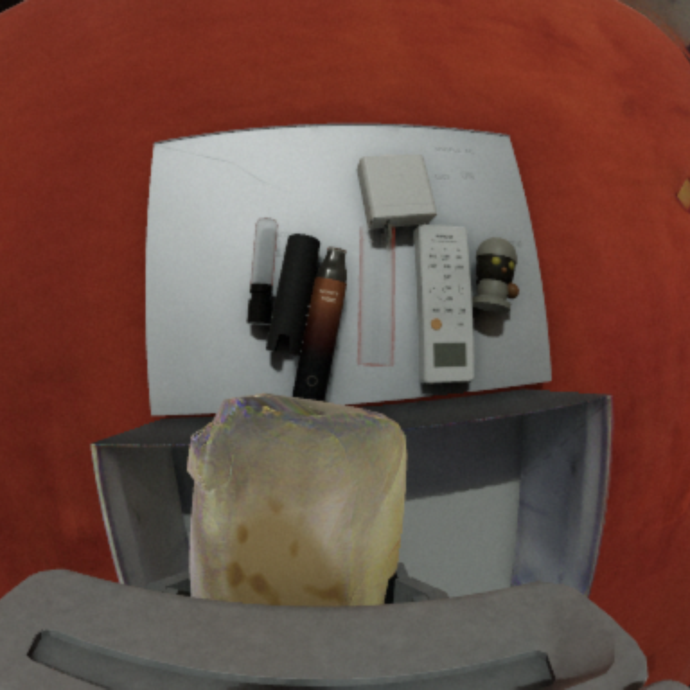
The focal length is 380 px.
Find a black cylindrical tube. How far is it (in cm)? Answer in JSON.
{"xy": [290, 317], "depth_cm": 27.5}
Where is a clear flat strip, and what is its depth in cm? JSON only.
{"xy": [372, 239], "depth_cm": 28.0}
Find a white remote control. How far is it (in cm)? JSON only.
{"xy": [441, 299], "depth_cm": 29.0}
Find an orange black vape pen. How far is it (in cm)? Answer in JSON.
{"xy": [318, 317], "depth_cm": 28.3}
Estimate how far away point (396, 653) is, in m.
0.080
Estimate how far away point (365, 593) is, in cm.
12.7
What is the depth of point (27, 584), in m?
0.088
